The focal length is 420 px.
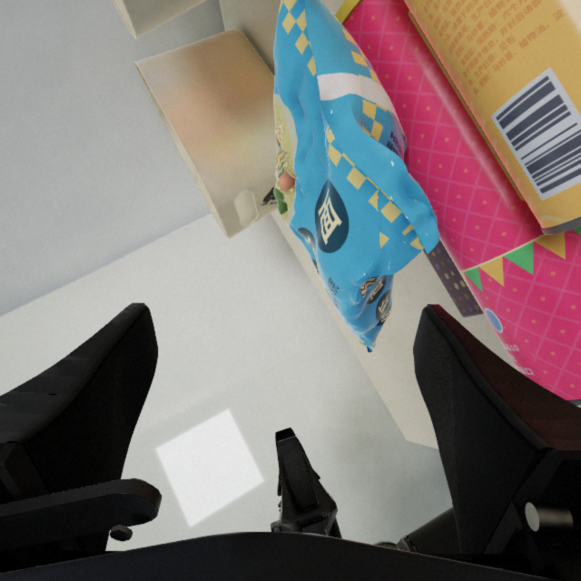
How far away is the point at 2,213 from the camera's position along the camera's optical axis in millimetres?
720

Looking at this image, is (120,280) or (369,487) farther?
(120,280)

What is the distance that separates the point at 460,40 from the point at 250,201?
1.718 ft

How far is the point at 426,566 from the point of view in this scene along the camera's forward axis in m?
0.056

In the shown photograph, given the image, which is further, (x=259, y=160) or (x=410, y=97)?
(x=259, y=160)

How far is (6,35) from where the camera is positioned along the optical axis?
19.28 inches

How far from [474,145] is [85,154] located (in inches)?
27.22

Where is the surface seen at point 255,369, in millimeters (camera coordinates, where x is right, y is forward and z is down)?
(-79, 951, 180)

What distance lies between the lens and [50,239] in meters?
0.840

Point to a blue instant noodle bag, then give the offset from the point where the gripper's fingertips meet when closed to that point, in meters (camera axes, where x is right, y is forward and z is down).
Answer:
(348, 194), offset (0.024, 0.022, -0.051)

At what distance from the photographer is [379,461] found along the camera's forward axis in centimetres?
89.3

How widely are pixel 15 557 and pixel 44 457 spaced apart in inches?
0.67

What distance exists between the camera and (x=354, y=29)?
19.2 centimetres

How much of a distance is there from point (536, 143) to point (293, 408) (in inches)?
33.73

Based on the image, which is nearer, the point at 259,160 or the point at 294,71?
the point at 294,71

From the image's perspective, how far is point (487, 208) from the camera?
0.179 meters

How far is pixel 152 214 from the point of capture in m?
0.942

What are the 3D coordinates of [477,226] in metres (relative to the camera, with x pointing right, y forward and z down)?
(0.082, 0.184, -0.028)
